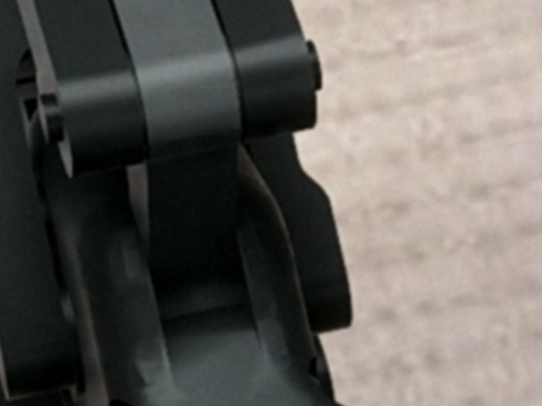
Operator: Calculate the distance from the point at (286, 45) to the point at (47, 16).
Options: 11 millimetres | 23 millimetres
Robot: 23 millimetres
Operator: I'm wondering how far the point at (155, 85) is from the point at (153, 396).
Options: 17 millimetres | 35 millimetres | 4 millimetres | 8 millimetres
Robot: 35 millimetres
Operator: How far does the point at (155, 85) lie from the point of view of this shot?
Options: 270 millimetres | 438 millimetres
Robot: 270 millimetres
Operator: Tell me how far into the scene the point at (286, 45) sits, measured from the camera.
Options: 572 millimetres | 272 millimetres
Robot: 272 millimetres
